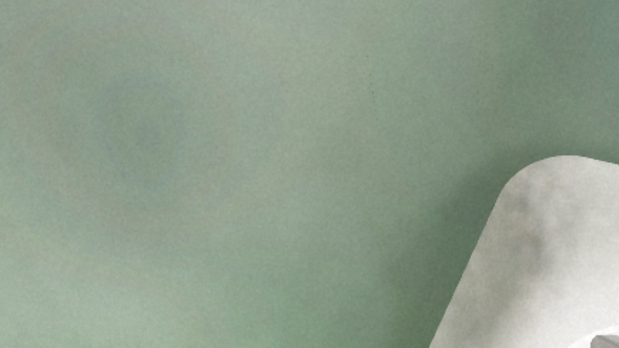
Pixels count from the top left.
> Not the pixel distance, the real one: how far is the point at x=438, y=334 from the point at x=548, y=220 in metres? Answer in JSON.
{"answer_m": 0.197}
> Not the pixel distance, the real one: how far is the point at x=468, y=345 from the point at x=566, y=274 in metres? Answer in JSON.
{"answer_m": 0.145}
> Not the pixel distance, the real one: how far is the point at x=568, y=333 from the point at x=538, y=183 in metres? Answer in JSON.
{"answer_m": 0.149}
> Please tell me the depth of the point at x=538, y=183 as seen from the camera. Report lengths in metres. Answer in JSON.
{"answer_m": 0.606}
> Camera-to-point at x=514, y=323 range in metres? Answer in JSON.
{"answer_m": 0.560}
